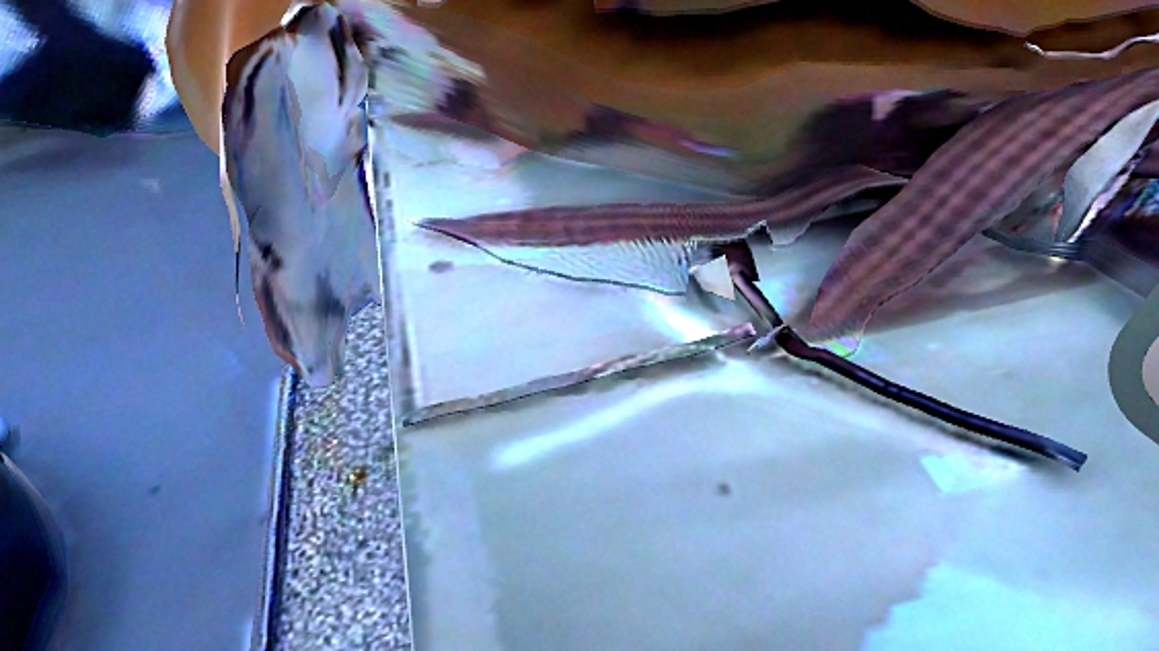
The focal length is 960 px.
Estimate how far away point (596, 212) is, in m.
0.472
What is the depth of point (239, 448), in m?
1.410
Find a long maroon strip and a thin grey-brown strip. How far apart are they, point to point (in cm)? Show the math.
Long maroon strip: at (601, 243), depth ~ 44.9 cm
Thin grey-brown strip: at (543, 383), depth ~ 37.2 cm
Difference in the image plane ~ 6.0 cm
Depth difference = 44.9 - 37.2 = 7.7 cm
Straight-line distance = sqrt(difference in the image plane**2 + depth difference**2) = sqrt(6.0**2 + 7.7**2) = 9.8 cm
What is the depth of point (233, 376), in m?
1.547
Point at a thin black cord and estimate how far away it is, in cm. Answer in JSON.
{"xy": [899, 391], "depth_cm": 35.3}
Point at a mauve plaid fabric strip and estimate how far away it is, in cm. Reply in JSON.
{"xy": [1014, 134], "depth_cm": 42.2}
